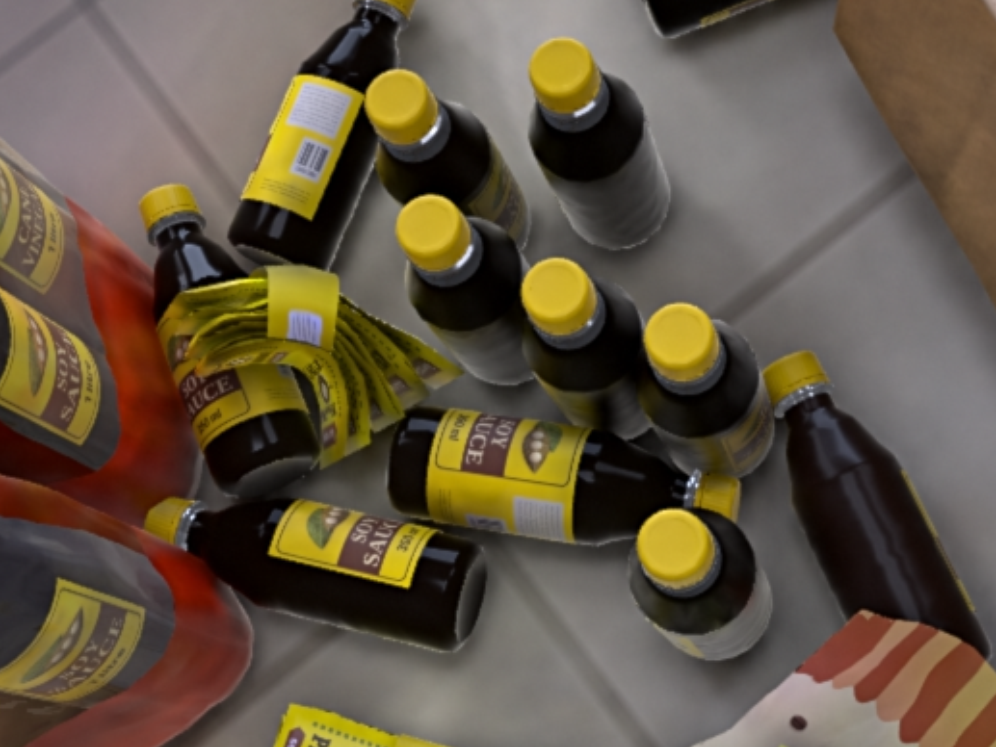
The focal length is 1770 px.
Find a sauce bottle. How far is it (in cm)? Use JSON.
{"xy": [471, 470], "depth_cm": 87.5}
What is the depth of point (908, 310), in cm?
92.3
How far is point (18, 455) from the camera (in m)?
0.78
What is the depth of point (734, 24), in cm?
98.6
